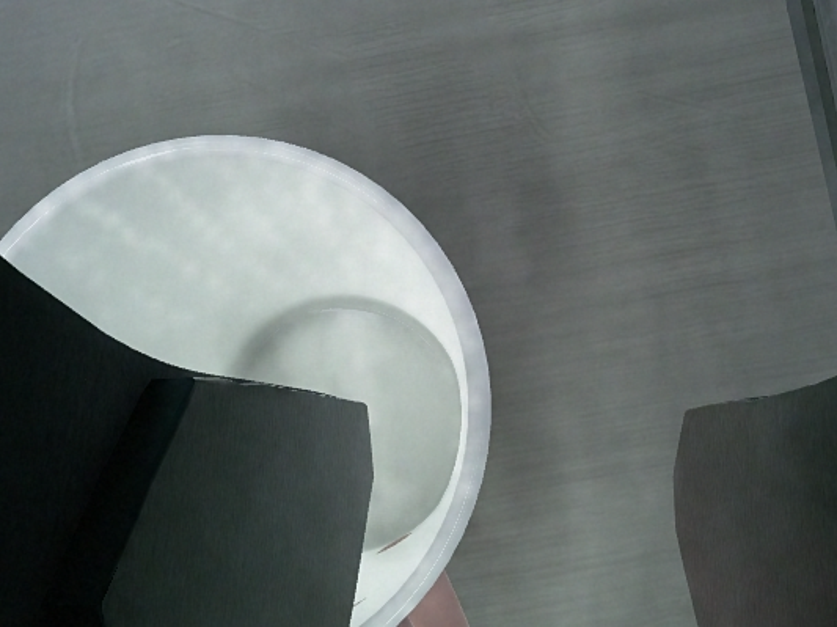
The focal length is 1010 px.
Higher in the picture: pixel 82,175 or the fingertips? Pixel 82,175
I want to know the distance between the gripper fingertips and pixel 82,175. 3.3 inches
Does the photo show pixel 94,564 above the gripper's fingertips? No
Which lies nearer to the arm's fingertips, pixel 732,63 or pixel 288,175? Pixel 288,175
